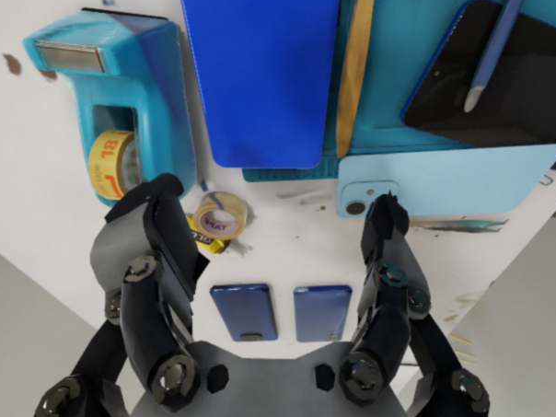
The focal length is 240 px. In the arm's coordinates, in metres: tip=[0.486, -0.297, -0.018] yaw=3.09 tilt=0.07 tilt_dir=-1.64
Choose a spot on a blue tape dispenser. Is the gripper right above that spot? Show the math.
Blue tape dispenser: pixel (126, 129)
Going straight down, the gripper lands at: (281, 156)
Error right in the picture ≈ -0.103 m
Error up in the picture ≈ 0.018 m
Picture right, in the arm's axes = (cos(yaw), sin(yaw)) = (cos(3.09), sin(3.09)) = (-0.999, 0.052)
Picture up, in the arm's axes = (-sin(yaw), cos(yaw)) = (-0.052, -0.999)
Move = error right · picture right + error up · picture up = -0.103 · (-0.999, 0.052) + 0.018 · (-0.052, -0.999) = (0.102, -0.023) m
Target = tip + move = (0.486, -0.297) + (0.102, -0.023) = (0.588, -0.320) m
Length of the move = √(0.102² + (-0.023)²) = 0.105 m
Lined up (within 0.02 m)? 0.105 ≥ 0.02, so no
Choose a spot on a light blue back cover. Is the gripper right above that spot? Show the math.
Light blue back cover: pixel (461, 171)
Going straight down, the gripper lands at: (281, 156)
Error right in the picture ≈ 0.143 m
Error up in the picture ≈ -0.022 m
Picture right, in the arm's axes = (cos(yaw), sin(yaw)) = (cos(3.09), sin(3.09)) = (-0.999, 0.052)
Picture up, in the arm's axes = (-sin(yaw), cos(yaw)) = (-0.052, -0.999)
Move = error right · picture right + error up · picture up = 0.143 · (-0.999, 0.052) + (-0.022) · (-0.052, -0.999) = (-0.142, 0.029) m
Target = tip + move = (0.486, -0.297) + (-0.142, 0.029) = (0.344, -0.268) m
Length of the move = √((-0.142)² + 0.029²) = 0.145 m
Lined up (within 0.02 m)? 0.145 ≥ 0.02, so no
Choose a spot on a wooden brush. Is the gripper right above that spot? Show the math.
Wooden brush: pixel (365, 7)
Going straight down, the gripper lands at: (281, 156)
Error right in the picture ≈ 0.044 m
Error up in the picture ≈ 0.083 m
Picture right, in the arm's axes = (cos(yaw), sin(yaw)) = (cos(3.09), sin(3.09)) = (-0.999, 0.052)
Picture up, in the arm's axes = (-sin(yaw), cos(yaw)) = (-0.052, -0.999)
Move = error right · picture right + error up · picture up = 0.044 · (-0.999, 0.052) + 0.083 · (-0.052, -0.999) = (-0.048, -0.081) m
Target = tip + move = (0.486, -0.297) + (-0.048, -0.081) = (0.438, -0.378) m
Length of the move = √((-0.048)² + (-0.081)²) = 0.094 m
Lined up (within 0.02 m)? 0.094 ≥ 0.02, so no
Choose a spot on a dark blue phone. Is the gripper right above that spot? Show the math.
Dark blue phone: pixel (319, 318)
Going straight down, the gripper lands at: (281, 156)
Error right in the picture ≈ 0.051 m
Error up in the picture ≈ -0.280 m
Picture right, in the arm's axes = (cos(yaw), sin(yaw)) = (cos(3.09), sin(3.09)) = (-0.999, 0.052)
Picture up, in the arm's axes = (-sin(yaw), cos(yaw)) = (-0.052, -0.999)
Move = error right · picture right + error up · picture up = 0.051 · (-0.999, 0.052) + (-0.280) · (-0.052, -0.999) = (-0.036, 0.282) m
Target = tip + move = (0.486, -0.297) + (-0.036, 0.282) = (0.450, -0.015) m
Length of the move = √((-0.036)² + 0.282²) = 0.284 m
Lined up (within 0.02 m)? 0.284 ≥ 0.02, so no
